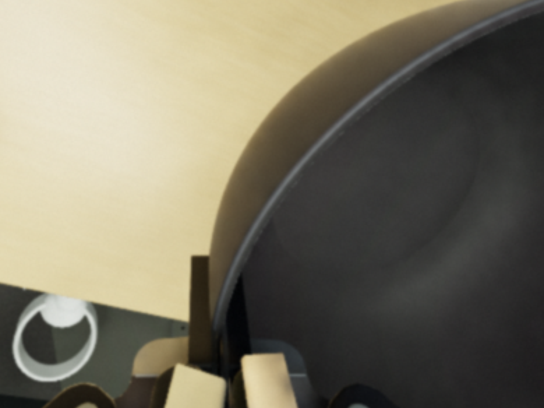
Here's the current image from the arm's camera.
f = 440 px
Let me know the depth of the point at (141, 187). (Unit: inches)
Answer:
Somewhere near 13.7 inches.
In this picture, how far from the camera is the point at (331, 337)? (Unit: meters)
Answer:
Roughly 0.208 meters.
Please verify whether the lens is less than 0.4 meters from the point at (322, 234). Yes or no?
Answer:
Yes
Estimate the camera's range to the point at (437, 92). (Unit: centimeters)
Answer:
17.4 centimeters.
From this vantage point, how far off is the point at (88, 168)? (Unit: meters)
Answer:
0.324 meters, roughly.
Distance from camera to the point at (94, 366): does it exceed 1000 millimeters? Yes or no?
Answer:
No
